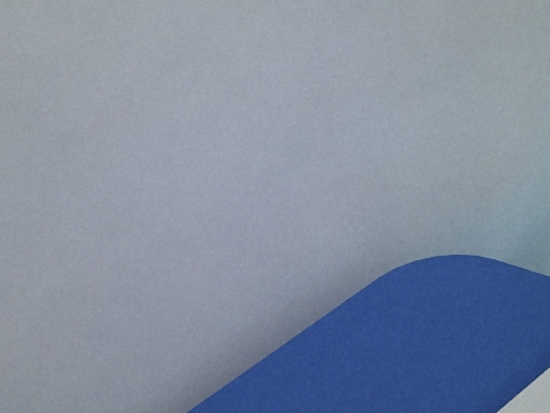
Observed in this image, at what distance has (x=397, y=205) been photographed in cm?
64.6

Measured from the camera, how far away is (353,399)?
0.535 meters

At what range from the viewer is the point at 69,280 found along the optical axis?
524 mm

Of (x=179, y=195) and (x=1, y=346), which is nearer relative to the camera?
(x=1, y=346)

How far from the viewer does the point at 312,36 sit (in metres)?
0.584

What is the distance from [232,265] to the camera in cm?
58.1

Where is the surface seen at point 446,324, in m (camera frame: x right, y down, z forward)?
(0.073, 0.050, 0.569)

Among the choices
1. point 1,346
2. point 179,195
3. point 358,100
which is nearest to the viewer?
point 1,346

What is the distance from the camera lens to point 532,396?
47.5 cm

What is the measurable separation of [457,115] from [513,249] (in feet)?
0.314

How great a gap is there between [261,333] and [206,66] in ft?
0.422

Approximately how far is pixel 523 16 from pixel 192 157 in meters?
0.218

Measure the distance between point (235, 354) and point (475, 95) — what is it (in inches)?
7.25

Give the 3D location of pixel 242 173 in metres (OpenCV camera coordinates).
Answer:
(-0.014, -0.014, 0.573)

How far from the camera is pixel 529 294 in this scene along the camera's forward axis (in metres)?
0.576

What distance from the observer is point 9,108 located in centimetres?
48.9

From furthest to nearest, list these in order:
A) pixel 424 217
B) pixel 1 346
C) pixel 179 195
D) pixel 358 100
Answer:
pixel 424 217 > pixel 358 100 > pixel 179 195 > pixel 1 346

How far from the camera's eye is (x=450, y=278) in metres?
0.600

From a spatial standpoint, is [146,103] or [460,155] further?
[460,155]

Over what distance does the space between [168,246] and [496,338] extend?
0.141 meters

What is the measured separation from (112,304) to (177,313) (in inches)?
1.37

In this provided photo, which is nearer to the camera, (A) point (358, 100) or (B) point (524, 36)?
(A) point (358, 100)

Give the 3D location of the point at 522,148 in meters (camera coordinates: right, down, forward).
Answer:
(0.130, -0.030, 0.704)
